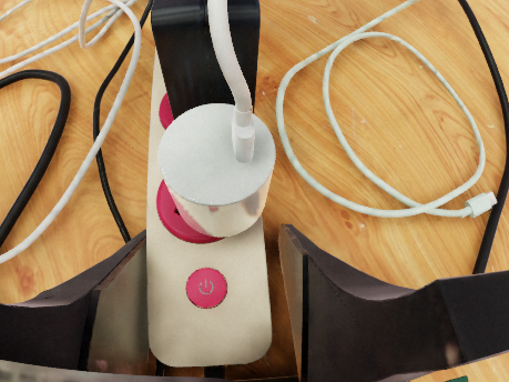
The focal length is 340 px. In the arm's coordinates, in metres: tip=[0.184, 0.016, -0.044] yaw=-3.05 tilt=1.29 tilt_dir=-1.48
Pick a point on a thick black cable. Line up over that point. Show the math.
Thick black cable: at (65, 91)
Where the gripper would land: (218, 227)
Gap right in the image ≈ -0.092 m
Gap up in the image ≈ 0.091 m
Image right, in the arm's axes = (cos(yaw), sin(yaw)) = (cos(-3.05), sin(-3.05)) = (-0.996, -0.091)
Image up, in the arm's axes = (-sin(yaw), cos(yaw)) = (0.091, -0.996)
Move = gap right × image right + gap up × image up = -0.092 × (-0.996, -0.091) + 0.091 × (0.091, -0.996) = (0.100, -0.082) m
Target = tip + move = (0.184, 0.016) + (0.100, -0.082) = (0.284, -0.066) m
Distance to move = √(0.100² + (-0.082)²) = 0.129 m
Lined up already (within 0.02 m)? 0.129 ≥ 0.02, so no
